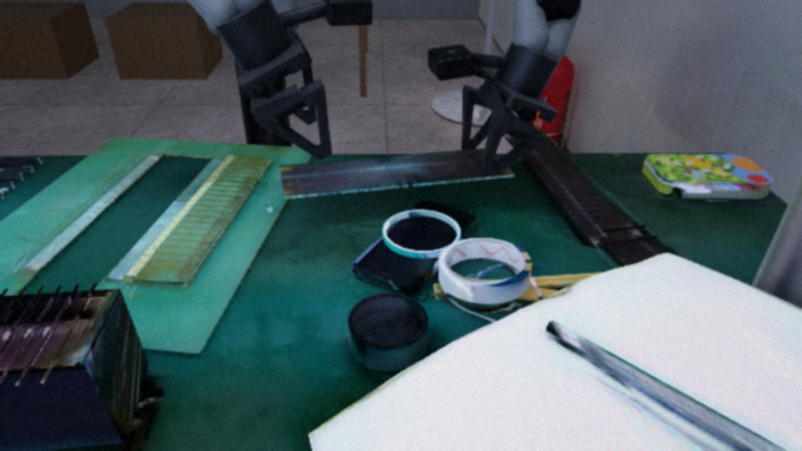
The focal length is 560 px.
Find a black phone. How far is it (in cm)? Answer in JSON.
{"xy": [366, 263], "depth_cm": 54.7}
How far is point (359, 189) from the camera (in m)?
0.609
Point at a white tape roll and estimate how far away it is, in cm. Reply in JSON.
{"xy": [518, 254], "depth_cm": 54.4}
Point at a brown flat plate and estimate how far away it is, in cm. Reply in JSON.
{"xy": [404, 173], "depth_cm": 64.3}
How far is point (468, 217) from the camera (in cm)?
62.2
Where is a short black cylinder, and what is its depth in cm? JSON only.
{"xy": [399, 340], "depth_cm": 46.4}
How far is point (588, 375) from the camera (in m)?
0.353
